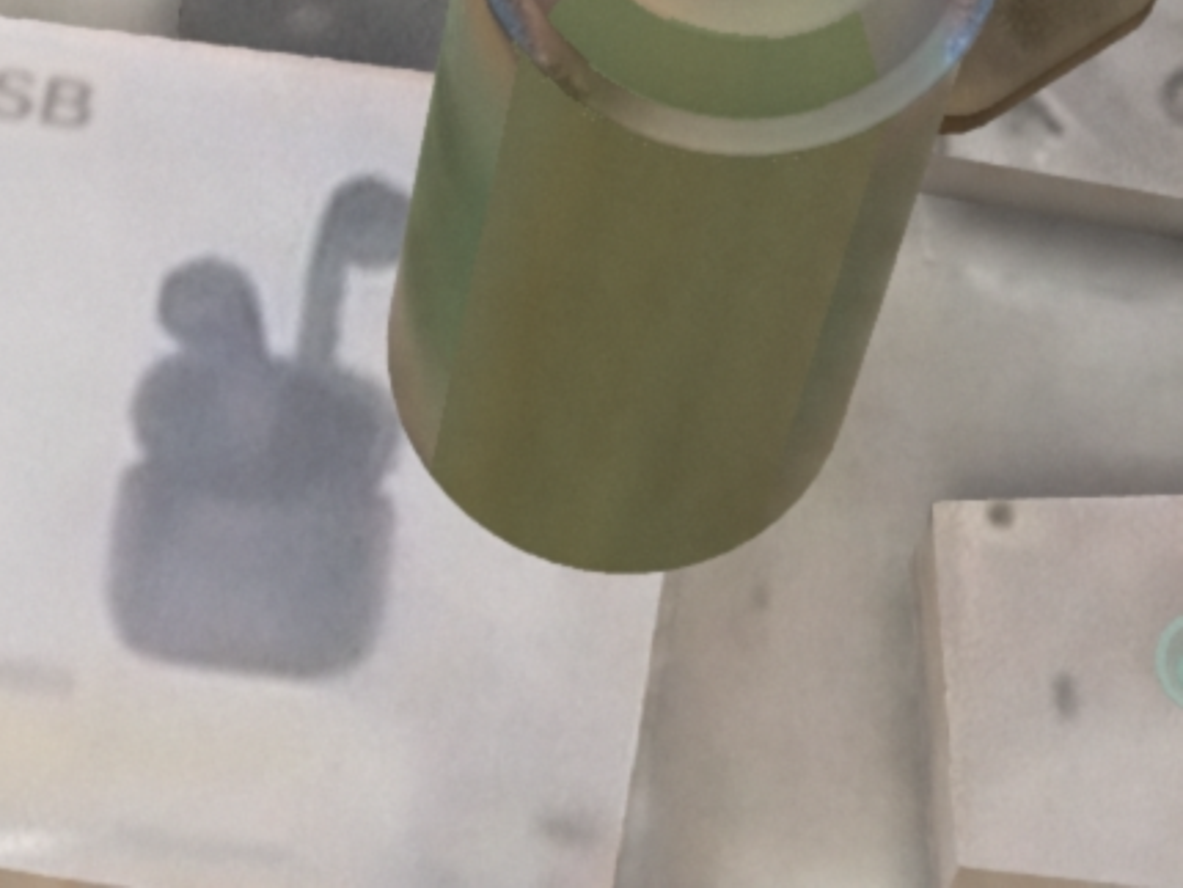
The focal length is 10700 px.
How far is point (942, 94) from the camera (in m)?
1.22
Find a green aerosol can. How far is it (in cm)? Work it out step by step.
Position in the image: (774, 39)
Endpoints: (446, 23), (918, 193)
Apparent span = sqrt((918 - 446)^2 + (193 - 23)^2) = 502 px
Actual span ≈ 5.9 cm
Depth = focal length * actual span / apparent span = 10700 * 5.9 / 502 = 125.8 cm
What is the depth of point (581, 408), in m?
1.29
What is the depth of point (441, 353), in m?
1.31
